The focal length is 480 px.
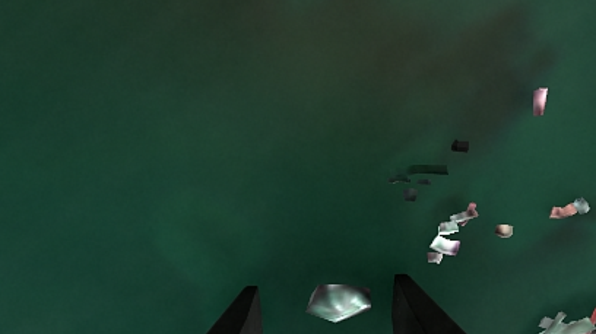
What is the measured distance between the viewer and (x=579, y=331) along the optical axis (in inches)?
4.29

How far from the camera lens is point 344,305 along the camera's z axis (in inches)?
4.37

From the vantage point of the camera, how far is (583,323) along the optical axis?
108mm

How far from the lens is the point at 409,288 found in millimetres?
100

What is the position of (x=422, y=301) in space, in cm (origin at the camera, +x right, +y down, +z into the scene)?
(2.5, 2.7, 9.3)

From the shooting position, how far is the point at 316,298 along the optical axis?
110 mm

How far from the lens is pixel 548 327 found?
0.381 ft

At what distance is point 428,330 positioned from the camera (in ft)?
0.265

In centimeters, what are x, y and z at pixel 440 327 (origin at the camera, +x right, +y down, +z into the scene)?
(2.5, 2.9, 8.2)

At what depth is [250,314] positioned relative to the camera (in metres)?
0.100
